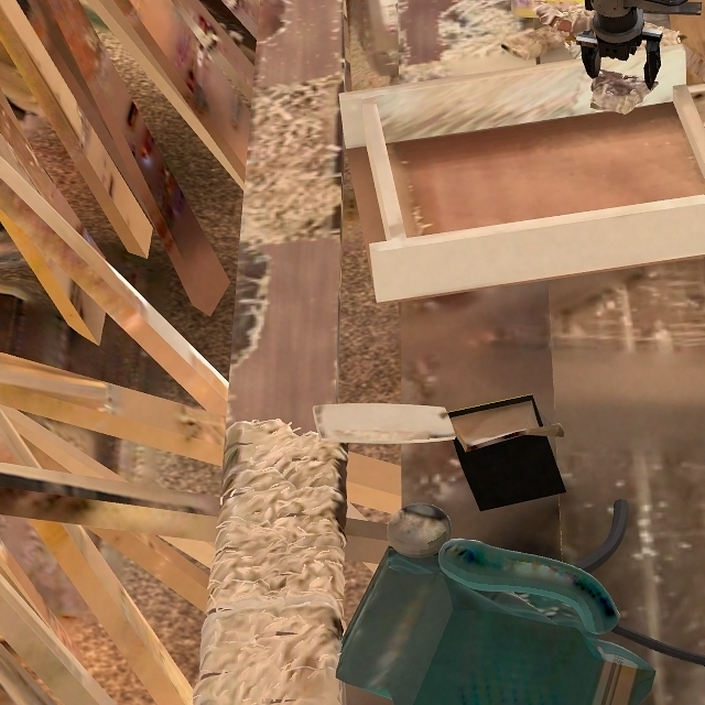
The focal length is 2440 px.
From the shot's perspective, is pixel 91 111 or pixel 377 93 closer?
pixel 377 93

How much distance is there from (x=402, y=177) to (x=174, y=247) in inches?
45.81

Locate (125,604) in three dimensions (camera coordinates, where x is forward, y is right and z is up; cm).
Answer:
(313.0, -29.2, -32.3)

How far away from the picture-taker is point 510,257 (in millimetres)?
2901

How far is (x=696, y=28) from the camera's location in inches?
180.09

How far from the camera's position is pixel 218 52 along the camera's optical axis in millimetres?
4428

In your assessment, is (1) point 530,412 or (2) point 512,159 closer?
(1) point 530,412

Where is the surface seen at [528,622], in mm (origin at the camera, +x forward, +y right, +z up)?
(2345, 169, -260)

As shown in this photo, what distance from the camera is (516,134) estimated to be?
317.4 centimetres

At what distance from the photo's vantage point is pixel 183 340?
11.069 feet

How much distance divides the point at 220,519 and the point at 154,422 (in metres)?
0.630

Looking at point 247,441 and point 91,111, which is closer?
point 247,441

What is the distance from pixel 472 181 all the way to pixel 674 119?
0.940 ft

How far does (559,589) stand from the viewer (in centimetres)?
231.0

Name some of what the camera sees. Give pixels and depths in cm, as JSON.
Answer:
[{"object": "green electric planer", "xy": [451, 638], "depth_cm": 233.3}, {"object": "leaning plank", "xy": [136, 224], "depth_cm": 432.4}]

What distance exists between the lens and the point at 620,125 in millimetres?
3168

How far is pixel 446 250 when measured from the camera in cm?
288.5

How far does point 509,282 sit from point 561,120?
1.166 ft
